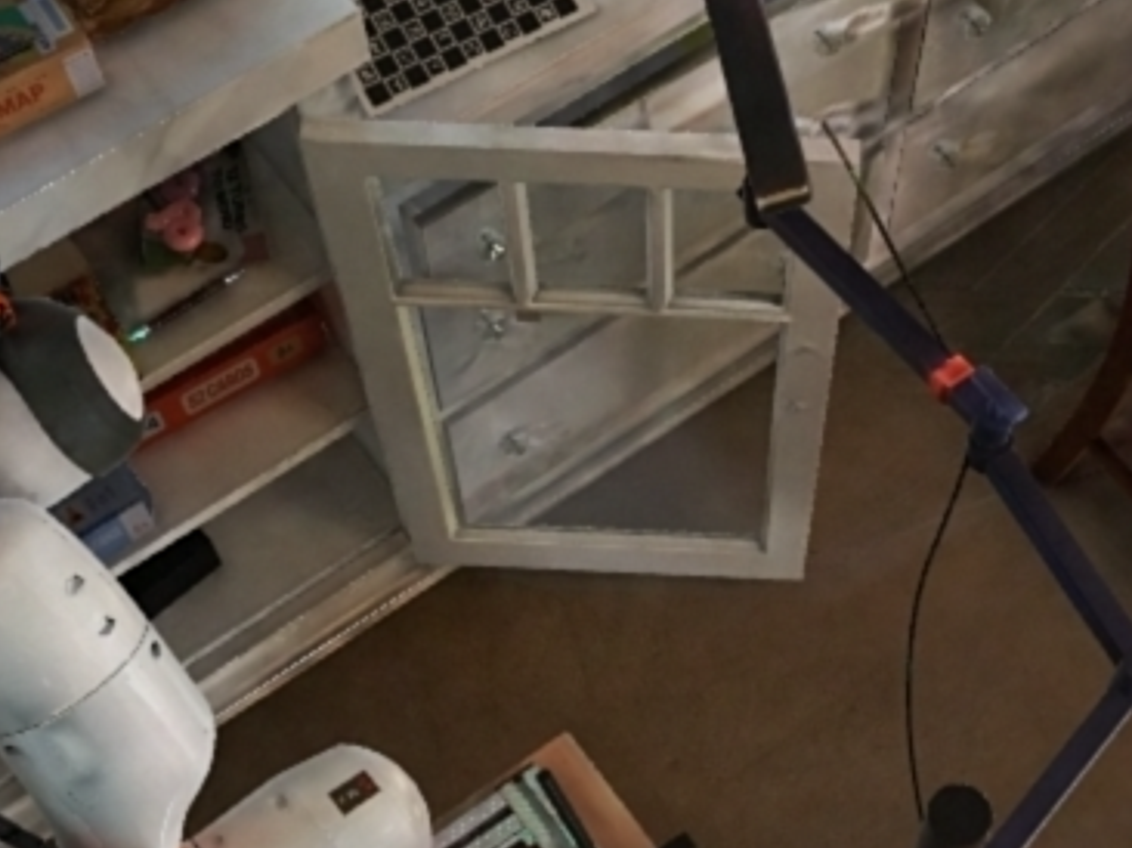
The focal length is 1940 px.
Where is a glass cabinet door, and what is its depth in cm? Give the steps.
Location: (518, 406)
Opposite edges: (356, 340), (831, 359)
Apparent size = √((831 − 356)² + (359 − 340)²) = 475 px
True size ≈ 49.3 cm
Distance = focal length × true size / apparent size = 1940 × 49.3 / 475 = 201.4 cm
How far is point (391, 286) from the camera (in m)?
1.91
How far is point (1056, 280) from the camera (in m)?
2.82
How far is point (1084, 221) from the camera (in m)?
2.87
